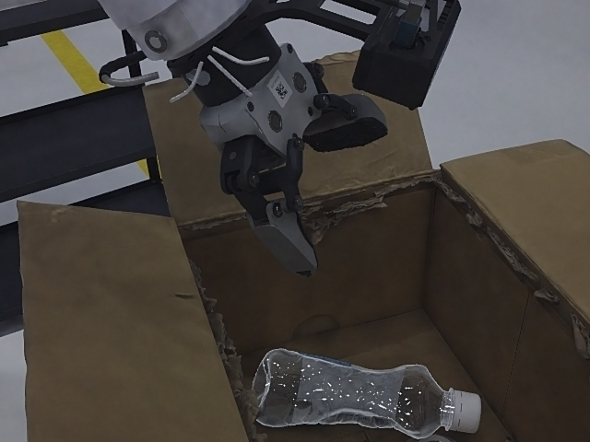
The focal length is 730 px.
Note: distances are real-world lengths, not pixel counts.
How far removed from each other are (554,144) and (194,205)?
31.4cm

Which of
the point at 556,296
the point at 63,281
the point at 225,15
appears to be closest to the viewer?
the point at 225,15

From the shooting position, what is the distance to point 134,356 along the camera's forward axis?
0.422 m

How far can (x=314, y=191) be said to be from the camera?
60.1cm

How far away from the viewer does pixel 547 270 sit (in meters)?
0.509

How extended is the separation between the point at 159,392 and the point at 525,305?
0.892 feet

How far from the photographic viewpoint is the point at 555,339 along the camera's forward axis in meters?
0.501

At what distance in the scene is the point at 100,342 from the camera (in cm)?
42.1

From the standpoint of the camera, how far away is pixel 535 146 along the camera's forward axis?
0.638 metres

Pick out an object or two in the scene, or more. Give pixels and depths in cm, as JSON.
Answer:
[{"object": "clear plastic bottle", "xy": [313, 390], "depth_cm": 56.2}]

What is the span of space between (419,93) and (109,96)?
5.577ft

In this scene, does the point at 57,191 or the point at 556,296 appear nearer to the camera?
the point at 556,296

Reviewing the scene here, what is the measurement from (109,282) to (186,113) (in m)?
0.171

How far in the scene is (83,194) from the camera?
7.355ft

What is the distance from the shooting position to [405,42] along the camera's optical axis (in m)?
0.366

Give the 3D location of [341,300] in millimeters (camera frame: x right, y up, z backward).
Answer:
(42, -73, -671)

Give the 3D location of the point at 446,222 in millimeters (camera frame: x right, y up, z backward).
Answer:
(128, -1, -624)

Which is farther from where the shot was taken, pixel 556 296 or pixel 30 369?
pixel 556 296
